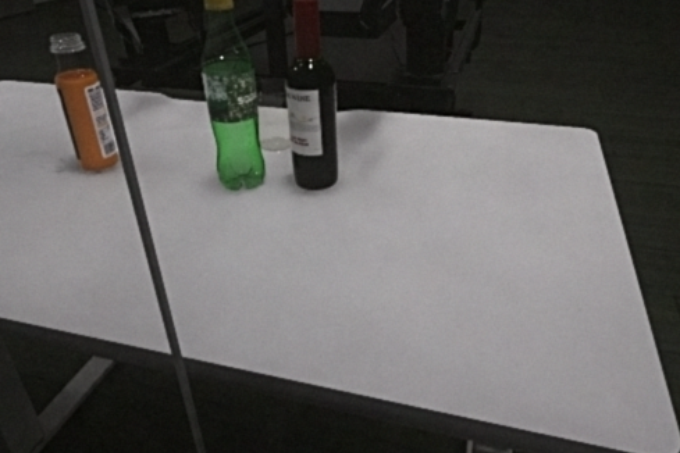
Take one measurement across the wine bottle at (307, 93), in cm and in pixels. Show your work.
Real size: about 5.9 cm
Edge pixels: (286, 95), (335, 92)
Size in the image = sqrt((335 - 286)^2 + (95 - 92)^2) = 49 px
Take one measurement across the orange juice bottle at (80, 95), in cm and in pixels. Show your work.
Real size: about 18.9 cm
Edge pixels: (64, 33), (100, 170)
Size in the image = sqrt((100 - 64)^2 + (170 - 33)^2) = 142 px
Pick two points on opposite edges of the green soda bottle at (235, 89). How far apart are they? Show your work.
Real size: about 5.9 cm
Edge pixels: (206, 93), (255, 87)
Size in the image = sqrt((255 - 206)^2 + (93 - 87)^2) = 49 px
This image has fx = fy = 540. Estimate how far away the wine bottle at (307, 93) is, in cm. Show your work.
Distance from the camera = focal length * real size / size in the image = 540 * 5.9 / 49 = 65.0 cm
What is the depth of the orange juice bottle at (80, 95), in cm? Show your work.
Distance from the camera = focal length * real size / size in the image = 540 * 18.9 / 142 = 71.9 cm
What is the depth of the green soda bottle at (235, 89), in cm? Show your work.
Distance from the camera = focal length * real size / size in the image = 540 * 5.9 / 49 = 65.0 cm
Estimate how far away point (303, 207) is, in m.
0.670
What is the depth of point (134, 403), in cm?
132.2
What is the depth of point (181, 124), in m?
0.919
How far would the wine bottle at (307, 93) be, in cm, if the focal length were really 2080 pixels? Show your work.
Distance from the camera = focal length * real size / size in the image = 2080 * 5.9 / 49 = 250.4 cm
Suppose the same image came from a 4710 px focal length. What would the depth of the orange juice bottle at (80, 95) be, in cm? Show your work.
Distance from the camera = focal length * real size / size in the image = 4710 * 18.9 / 142 = 626.9 cm
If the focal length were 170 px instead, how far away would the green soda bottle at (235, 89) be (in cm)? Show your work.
Distance from the camera = focal length * real size / size in the image = 170 * 5.9 / 49 = 20.5 cm
